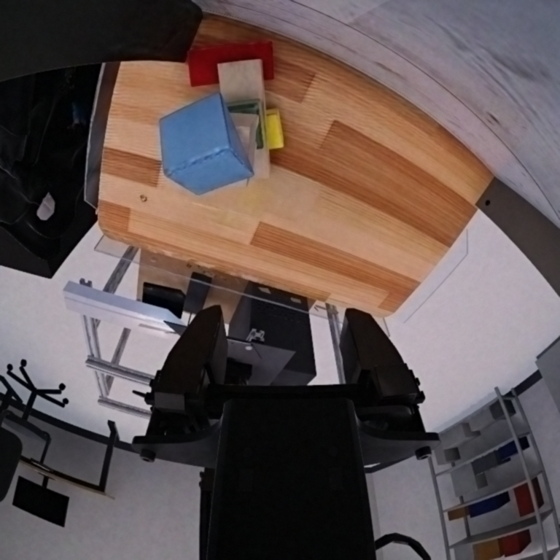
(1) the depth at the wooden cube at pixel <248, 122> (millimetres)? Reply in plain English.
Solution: Around 112 mm.
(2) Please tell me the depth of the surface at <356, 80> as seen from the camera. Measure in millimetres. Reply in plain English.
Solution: 191 mm, roughly.
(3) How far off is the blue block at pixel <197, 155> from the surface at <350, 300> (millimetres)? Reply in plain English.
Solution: The distance is about 296 mm.
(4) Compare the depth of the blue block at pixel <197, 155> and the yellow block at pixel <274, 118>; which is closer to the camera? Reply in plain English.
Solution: Going with the blue block.
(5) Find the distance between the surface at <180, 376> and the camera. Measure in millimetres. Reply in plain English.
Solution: About 88 mm from the camera.
